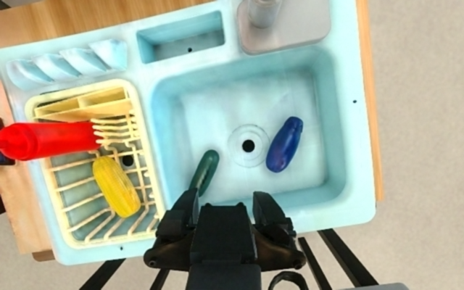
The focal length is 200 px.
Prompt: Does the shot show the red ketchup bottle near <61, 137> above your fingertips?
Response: yes

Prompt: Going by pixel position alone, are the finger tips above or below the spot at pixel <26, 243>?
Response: above

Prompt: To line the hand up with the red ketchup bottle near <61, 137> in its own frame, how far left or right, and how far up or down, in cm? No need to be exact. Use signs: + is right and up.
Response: (-17, 6)

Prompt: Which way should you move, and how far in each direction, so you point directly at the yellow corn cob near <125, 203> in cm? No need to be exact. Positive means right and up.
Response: (-13, -4)

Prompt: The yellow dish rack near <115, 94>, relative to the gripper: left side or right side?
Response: left

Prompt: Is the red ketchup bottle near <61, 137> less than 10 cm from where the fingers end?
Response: no

